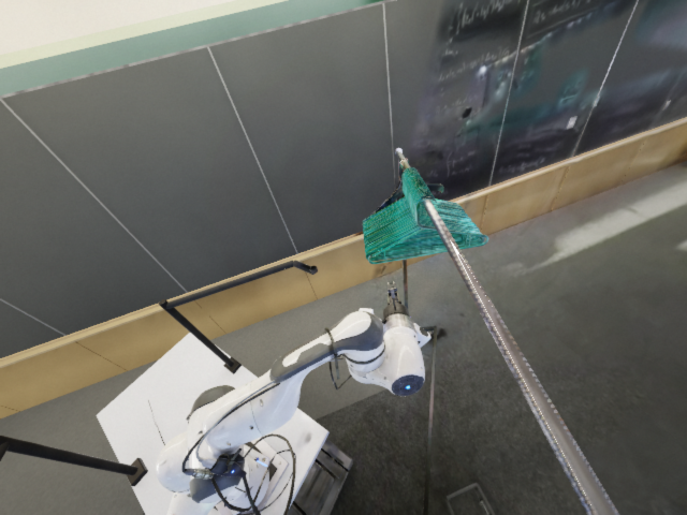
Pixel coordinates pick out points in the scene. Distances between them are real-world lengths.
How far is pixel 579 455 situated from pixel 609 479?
1828mm

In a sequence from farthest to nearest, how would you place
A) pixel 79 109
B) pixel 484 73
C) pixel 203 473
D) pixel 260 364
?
pixel 260 364, pixel 484 73, pixel 79 109, pixel 203 473

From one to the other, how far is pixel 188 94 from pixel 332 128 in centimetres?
88.3

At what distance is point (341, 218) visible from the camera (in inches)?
83.67

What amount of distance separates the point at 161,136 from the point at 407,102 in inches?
65.72

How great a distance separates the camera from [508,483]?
130.8 centimetres

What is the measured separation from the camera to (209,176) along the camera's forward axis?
5.325ft

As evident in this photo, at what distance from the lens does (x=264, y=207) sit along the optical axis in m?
1.861

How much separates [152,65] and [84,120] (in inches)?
19.62

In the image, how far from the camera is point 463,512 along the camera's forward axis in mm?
1263

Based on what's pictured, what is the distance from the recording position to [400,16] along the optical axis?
1.426 metres

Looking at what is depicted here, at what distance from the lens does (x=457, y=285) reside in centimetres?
238.7

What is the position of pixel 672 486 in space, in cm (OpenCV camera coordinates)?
(168.5, 117.4, 118.7)

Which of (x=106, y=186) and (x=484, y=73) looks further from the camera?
(x=484, y=73)

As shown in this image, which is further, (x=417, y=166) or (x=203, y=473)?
(x=417, y=166)

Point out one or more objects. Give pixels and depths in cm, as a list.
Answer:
- green hangers [384, 231]: 89.1 cm
- clothes rack [560, 442]: 26.0 cm

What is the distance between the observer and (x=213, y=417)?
45.8cm

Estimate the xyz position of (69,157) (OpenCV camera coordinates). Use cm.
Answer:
(-160.5, -58.7, 135.6)
